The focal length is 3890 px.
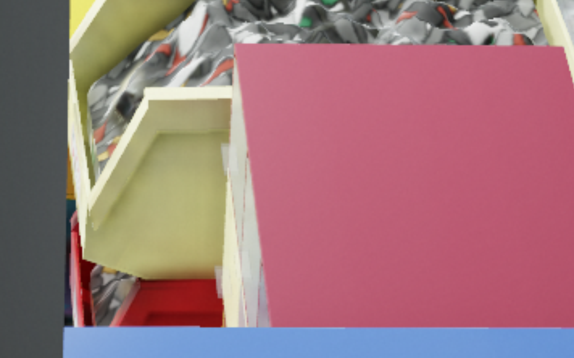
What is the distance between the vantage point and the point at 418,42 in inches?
68.48

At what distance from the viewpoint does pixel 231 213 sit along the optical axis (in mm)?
1643

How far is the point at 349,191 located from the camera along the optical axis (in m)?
1.536

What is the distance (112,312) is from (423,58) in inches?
9.95

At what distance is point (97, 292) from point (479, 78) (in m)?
0.289

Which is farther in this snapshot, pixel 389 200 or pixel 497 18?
pixel 497 18

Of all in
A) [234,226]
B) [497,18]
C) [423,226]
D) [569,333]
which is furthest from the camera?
[497,18]

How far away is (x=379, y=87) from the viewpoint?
5.268ft

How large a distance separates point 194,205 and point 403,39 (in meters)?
0.121

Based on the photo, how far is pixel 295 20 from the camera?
1.755 meters

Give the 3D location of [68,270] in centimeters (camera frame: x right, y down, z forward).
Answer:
(-10.5, 4.4, 187.6)

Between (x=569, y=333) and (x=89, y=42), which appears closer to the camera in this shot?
(x=569, y=333)

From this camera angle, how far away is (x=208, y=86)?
1.714 metres

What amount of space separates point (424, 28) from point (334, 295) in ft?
1.009

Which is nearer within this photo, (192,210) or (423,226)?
(423,226)

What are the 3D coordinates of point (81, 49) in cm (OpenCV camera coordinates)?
(-9.4, -5.9, 178.3)

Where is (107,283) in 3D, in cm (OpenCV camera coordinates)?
(-8.5, 4.9, 183.2)

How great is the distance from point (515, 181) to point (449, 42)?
0.681 feet

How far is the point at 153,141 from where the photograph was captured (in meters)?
1.685

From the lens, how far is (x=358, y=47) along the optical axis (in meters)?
1.633

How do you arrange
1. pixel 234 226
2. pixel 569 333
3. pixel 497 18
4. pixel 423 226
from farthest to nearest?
1. pixel 497 18
2. pixel 234 226
3. pixel 423 226
4. pixel 569 333

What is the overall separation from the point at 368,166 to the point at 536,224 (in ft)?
0.247

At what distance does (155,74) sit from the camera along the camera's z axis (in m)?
1.752
